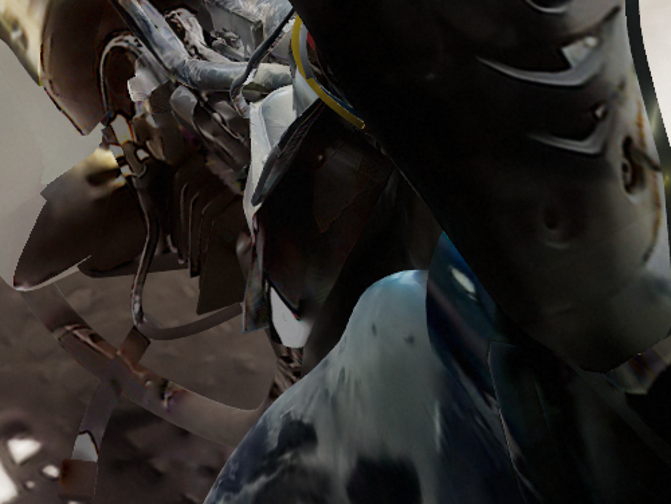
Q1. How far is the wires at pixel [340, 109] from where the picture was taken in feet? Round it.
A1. Close to 5 feet.

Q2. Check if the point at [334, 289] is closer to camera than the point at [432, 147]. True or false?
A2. False.

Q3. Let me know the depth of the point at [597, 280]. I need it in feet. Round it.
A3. That's 5 feet.

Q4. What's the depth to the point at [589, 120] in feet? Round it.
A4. Estimated at 5 feet.

